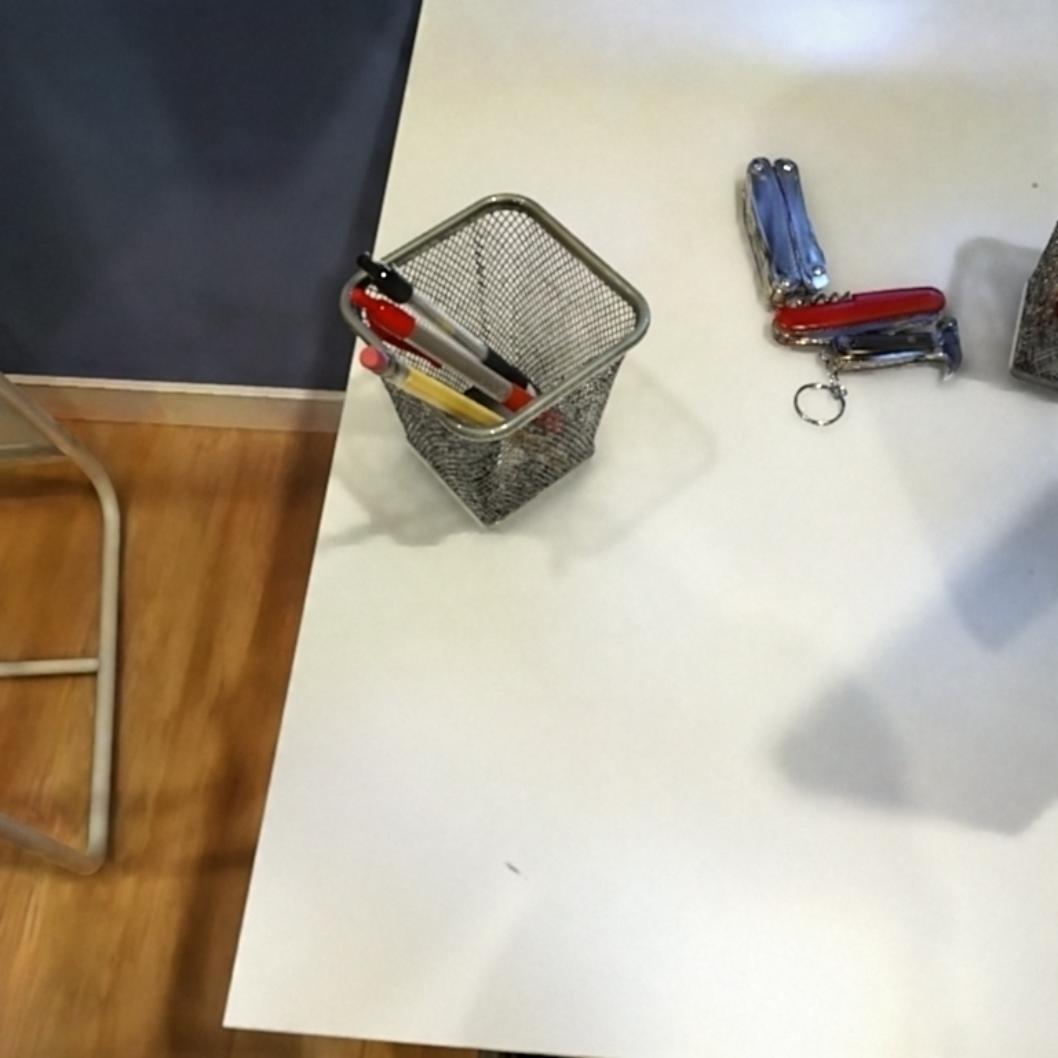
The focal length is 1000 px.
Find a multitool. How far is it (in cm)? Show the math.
Location: (783, 251)
Edge pixels: (748, 239), (811, 222)
Apparent size = sqrt((811 - 748)**2 + (239 - 222)**2) = 65 px
Physical size ~ 3.4 cm
Distance from the camera = focal length * physical size / apparent size = 1000 * 3.4 / 65 = 52.3 cm
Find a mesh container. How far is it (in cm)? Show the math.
Location: (426, 441)
Edge pixels: (425, 232), (591, 461)
Apparent size = sqrt((591 - 425)**2 + (461 - 232)**2) = 283 px
Physical size ~ 13.3 cm
Distance from the camera = focal length * physical size / apparent size = 1000 * 13.3 / 283 = 47.0 cm
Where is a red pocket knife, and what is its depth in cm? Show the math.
Location: (799, 331)
Edge pixels: (771, 325), (944, 307)
Apparent size = sqrt((944 - 771)**2 + (325 - 307)**2) = 174 px
Physical size ~ 9.1 cm
Distance from the camera = focal length * physical size / apparent size = 1000 * 9.1 / 174 = 52.3 cm
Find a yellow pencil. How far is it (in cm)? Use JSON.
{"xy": [409, 375], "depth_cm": 33.4}
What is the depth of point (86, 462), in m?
1.239
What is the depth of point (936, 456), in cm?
49.6
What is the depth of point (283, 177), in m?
0.989
